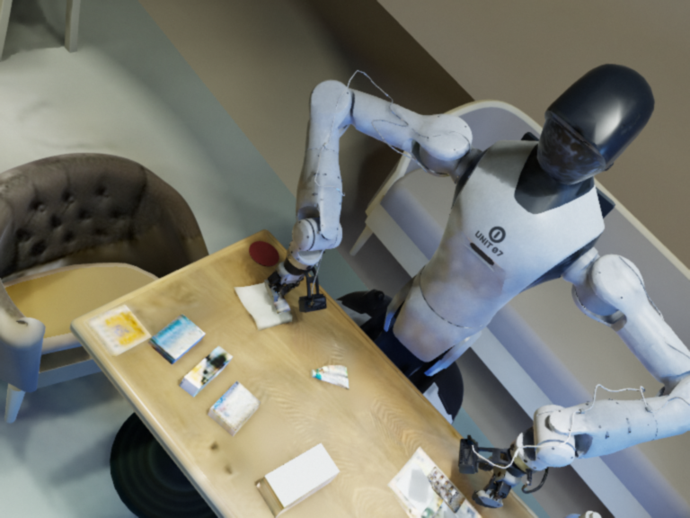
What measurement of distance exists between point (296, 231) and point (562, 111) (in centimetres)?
63.7

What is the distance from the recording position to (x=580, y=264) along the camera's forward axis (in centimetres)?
139.9

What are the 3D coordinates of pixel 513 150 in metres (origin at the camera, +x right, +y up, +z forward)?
(0.370, 0.238, 1.424)

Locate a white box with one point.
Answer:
[282, 486]

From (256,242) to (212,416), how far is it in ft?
1.847

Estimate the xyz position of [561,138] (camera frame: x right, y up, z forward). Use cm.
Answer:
(40.5, 22.6, 121.5)

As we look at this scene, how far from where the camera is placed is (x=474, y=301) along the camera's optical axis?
158.1 centimetres

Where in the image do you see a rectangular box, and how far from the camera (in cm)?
(195, 385), 140.5 cm

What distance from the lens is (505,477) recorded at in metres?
1.346

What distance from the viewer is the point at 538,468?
1296 mm

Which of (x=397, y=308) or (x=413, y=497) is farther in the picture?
(x=397, y=308)

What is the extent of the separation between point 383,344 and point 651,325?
0.985 meters

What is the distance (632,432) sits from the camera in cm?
125.7

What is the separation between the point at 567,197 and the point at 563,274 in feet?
0.592

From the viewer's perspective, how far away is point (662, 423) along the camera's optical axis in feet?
4.180

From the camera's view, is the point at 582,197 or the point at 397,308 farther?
the point at 397,308

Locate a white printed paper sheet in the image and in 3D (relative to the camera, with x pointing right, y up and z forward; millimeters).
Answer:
[466, 509], at (295, -605, 1570)

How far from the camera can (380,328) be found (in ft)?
8.170

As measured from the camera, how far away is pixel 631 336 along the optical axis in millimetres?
1367
